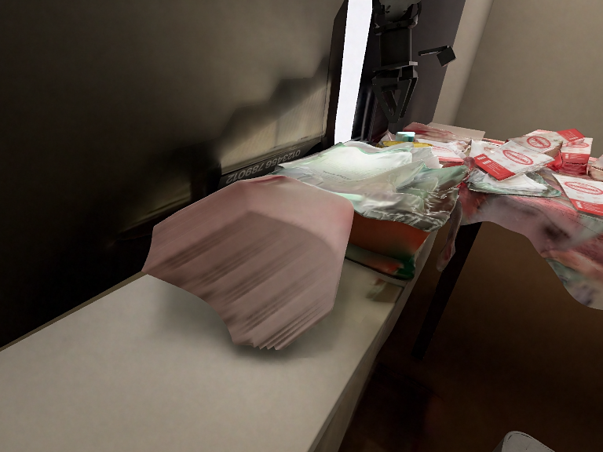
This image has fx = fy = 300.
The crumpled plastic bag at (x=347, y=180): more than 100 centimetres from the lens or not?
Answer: No.
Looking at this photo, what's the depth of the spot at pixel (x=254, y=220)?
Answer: 25.7 centimetres.
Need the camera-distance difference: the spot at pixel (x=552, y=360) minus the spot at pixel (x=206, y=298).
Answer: The spot at pixel (x=552, y=360) sits 91.5 centimetres further back.
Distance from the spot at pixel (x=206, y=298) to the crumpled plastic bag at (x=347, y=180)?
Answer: That's roughly 28.6 centimetres.
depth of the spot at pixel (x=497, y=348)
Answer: The camera is 120.6 centimetres from the spot at pixel (x=497, y=348).
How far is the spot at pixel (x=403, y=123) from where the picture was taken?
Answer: Approximately 106.7 centimetres.
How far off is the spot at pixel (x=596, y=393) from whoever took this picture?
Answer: It's 106.4 centimetres away.
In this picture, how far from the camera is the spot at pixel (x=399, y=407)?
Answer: It's roughly 96.5 centimetres from the lens.
